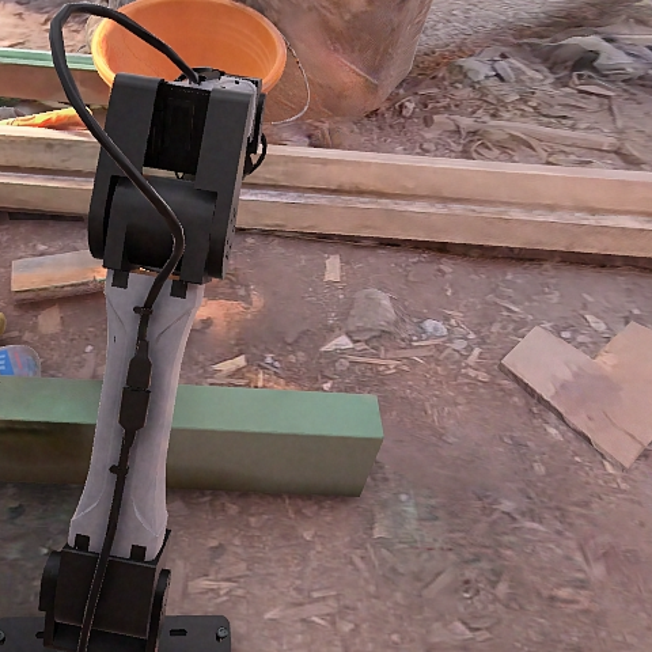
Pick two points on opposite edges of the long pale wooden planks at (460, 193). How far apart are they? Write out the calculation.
True size ≈ 11.3 cm
Opposite edges: (457, 243), (463, 159)
Apparent size = √((463 - 457)² + (243 - 159)²) = 84 px
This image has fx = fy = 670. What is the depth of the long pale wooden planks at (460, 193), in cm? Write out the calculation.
Depth = focal length · true size / apparent size = 670 · 11.3 / 84 = 90.1 cm
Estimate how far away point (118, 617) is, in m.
0.463
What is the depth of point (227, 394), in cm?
64.7
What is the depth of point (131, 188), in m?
0.438
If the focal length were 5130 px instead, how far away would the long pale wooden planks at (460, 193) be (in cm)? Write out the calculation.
Depth = focal length · true size / apparent size = 5130 · 11.3 / 84 = 690.1 cm
